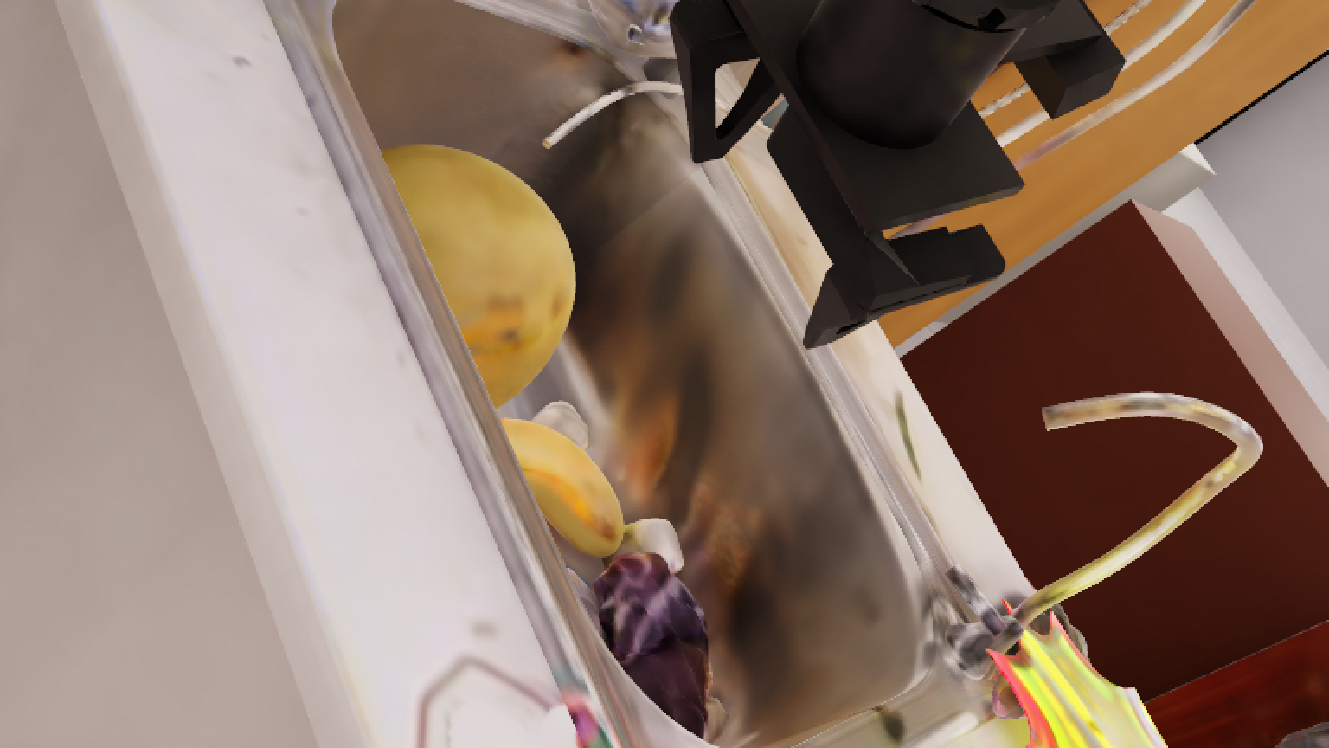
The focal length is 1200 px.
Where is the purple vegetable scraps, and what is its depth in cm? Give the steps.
Position in the image: (632, 598)
Edges: (633, 552), (658, 640)
Size in the image = √((658 − 633)² + (640 − 552)²) = 91 px
True size ≈ 6.1 cm
Depth = focal length × true size ÷ size in the image = 1200 × 6.1 ÷ 91 = 80.4 cm
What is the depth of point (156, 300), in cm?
55.3
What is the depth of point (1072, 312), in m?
2.21
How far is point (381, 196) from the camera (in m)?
0.55
